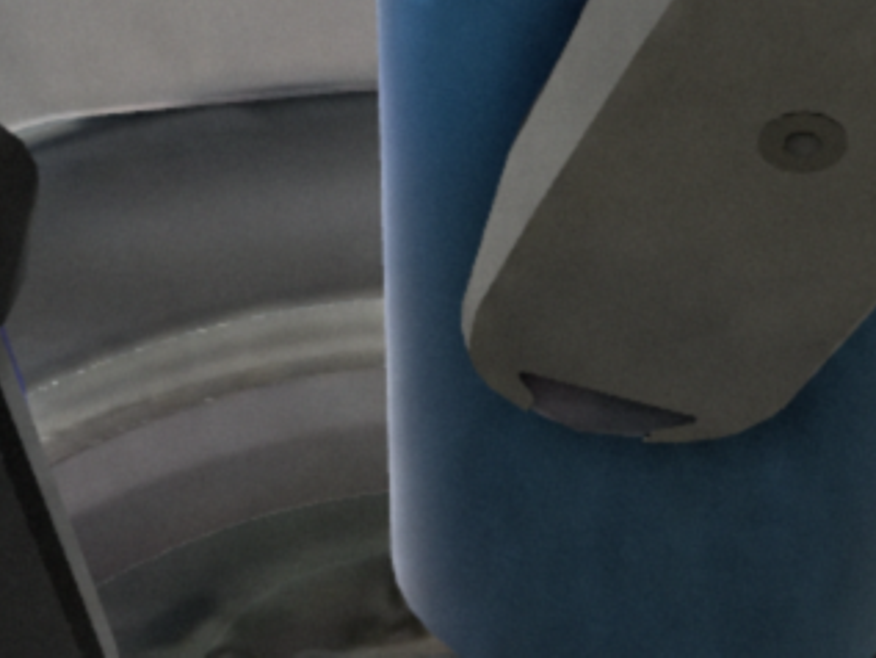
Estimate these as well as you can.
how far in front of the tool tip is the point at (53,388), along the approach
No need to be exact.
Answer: about 0.19 m
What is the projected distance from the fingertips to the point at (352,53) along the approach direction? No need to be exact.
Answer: about 0.22 m
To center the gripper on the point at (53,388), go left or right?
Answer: left
